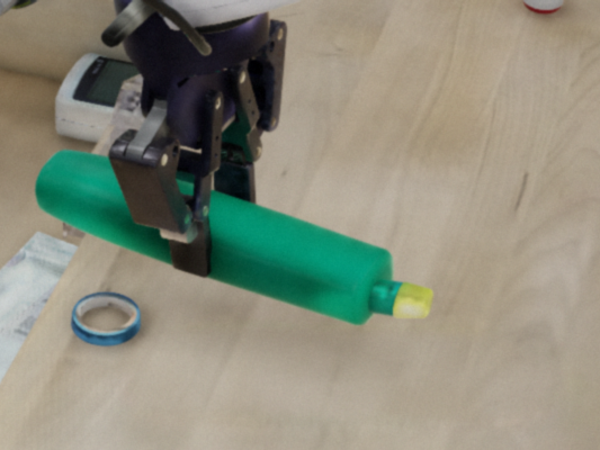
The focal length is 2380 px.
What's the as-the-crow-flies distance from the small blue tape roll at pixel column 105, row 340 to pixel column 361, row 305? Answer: roughly 0.5 ft
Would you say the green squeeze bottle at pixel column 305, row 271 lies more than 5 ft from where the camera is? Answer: nope
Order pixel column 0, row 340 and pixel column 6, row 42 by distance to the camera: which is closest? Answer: pixel column 0, row 340
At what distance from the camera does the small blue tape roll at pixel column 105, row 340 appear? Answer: roughly 4.2 ft
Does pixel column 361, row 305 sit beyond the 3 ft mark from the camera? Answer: yep
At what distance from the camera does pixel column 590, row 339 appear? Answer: roughly 4.2 ft
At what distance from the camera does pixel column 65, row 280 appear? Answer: roughly 4.3 ft
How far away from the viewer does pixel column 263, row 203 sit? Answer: roughly 4.5 ft
